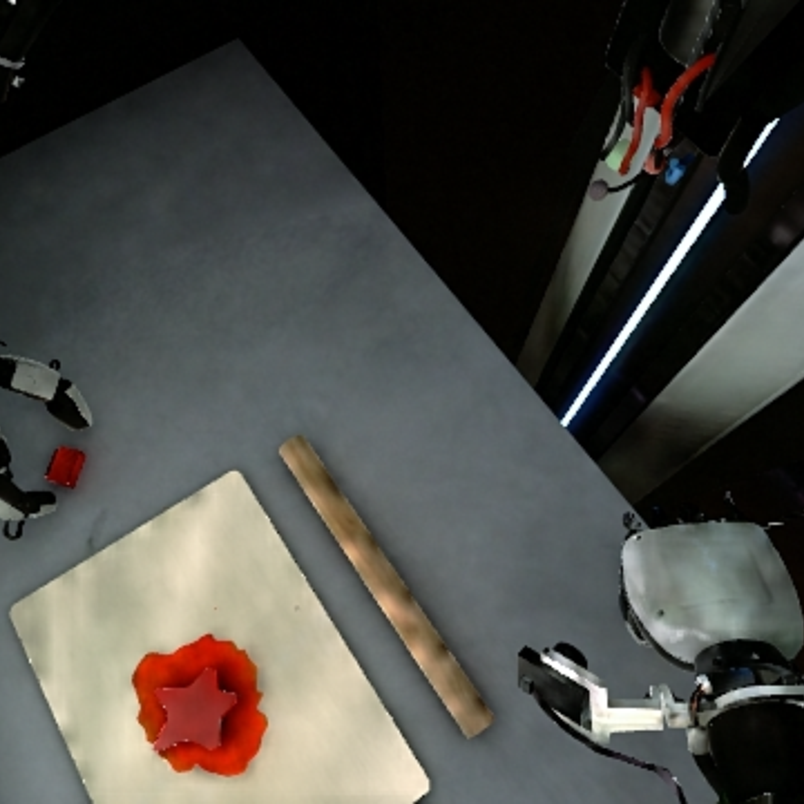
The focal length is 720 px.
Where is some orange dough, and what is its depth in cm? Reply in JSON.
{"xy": [240, 718], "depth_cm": 56.4}
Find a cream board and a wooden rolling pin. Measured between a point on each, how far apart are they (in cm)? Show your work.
Cream board: at (97, 604), depth ~ 60.5 cm
Wooden rolling pin: at (470, 709), depth ~ 54.7 cm
Difference across the image ~ 30.8 cm
Depth difference = 60.5 - 54.7 = 5.8 cm
Distance = sqrt(difference across the image**2 + depth difference**2) = sqrt(30.8**2 + 5.8**2) = 31.3 cm
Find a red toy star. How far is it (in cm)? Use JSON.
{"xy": [197, 724], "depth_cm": 55.5}
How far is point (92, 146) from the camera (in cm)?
79.9
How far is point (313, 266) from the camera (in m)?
0.730
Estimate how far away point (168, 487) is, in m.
0.649
